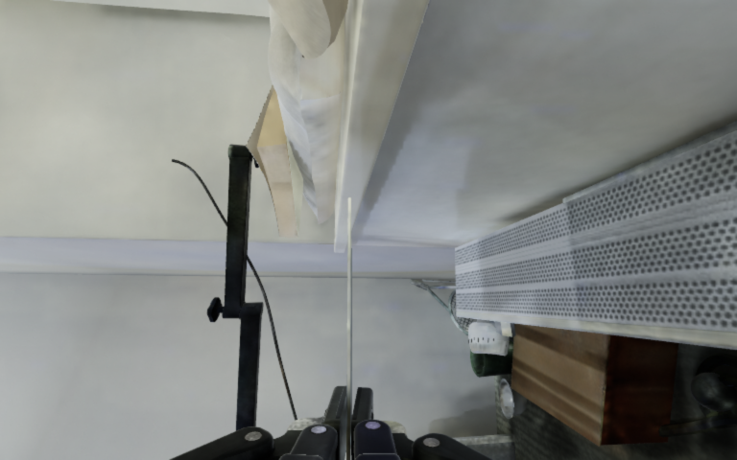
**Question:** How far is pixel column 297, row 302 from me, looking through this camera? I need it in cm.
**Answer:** Approximately 167.4 centimeters

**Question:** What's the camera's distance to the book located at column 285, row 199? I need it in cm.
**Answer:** Approximately 44.8 centimeters

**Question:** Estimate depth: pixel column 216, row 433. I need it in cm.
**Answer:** Approximately 154.4 centimeters

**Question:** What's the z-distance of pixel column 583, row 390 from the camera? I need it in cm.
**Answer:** Approximately 86.6 centimeters

